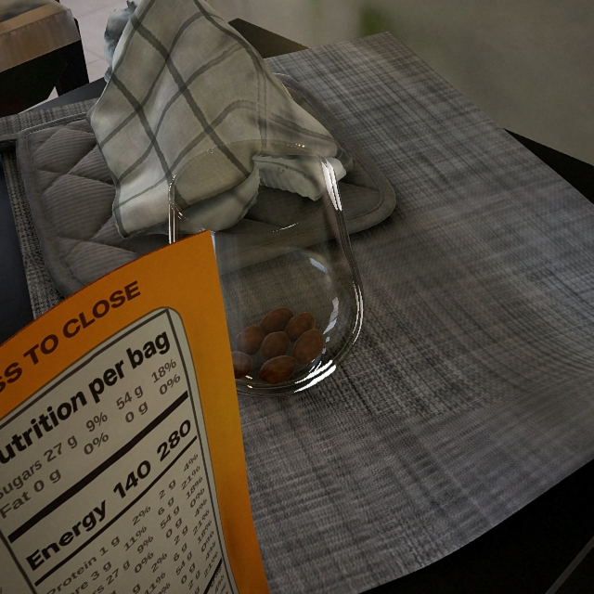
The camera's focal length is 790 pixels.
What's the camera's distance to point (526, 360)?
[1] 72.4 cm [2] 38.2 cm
[2]
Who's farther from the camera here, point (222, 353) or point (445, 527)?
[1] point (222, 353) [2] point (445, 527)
[2]
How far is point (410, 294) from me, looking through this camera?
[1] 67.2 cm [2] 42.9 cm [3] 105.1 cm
[2]
